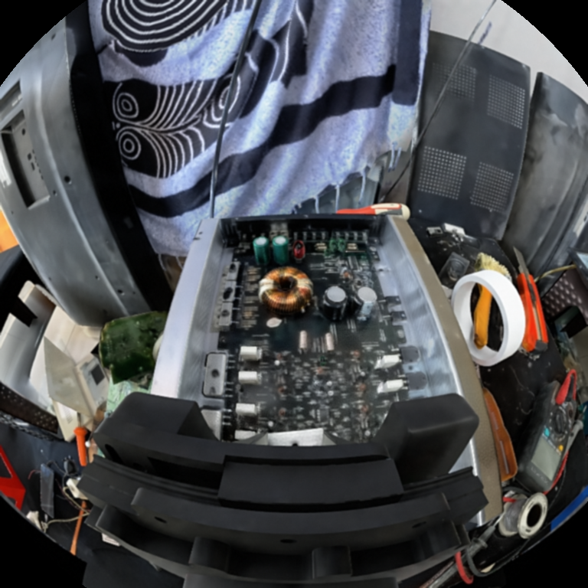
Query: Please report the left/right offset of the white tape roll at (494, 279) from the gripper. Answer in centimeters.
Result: Right by 17cm.
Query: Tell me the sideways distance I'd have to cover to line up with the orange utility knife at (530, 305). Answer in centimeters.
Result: Right by 31cm.
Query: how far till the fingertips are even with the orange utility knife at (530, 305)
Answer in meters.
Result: About 0.10m.
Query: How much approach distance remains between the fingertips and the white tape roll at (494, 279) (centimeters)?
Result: About 5cm.
